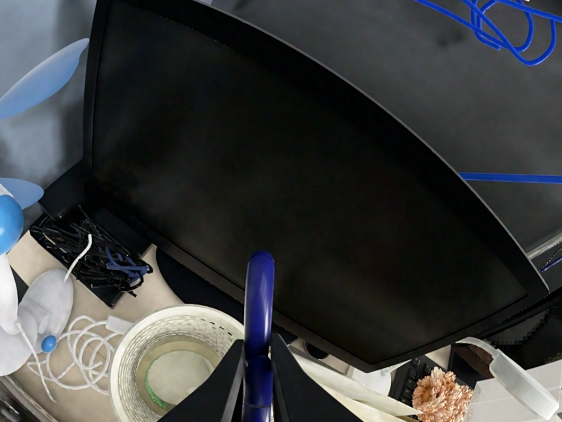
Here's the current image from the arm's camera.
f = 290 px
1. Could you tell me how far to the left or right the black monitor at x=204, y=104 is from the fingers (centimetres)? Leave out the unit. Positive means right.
-3.8
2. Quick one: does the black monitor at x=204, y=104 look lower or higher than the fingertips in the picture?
higher
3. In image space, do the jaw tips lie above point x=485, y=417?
yes
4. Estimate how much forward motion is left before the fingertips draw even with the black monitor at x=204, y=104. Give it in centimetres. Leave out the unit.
12.5
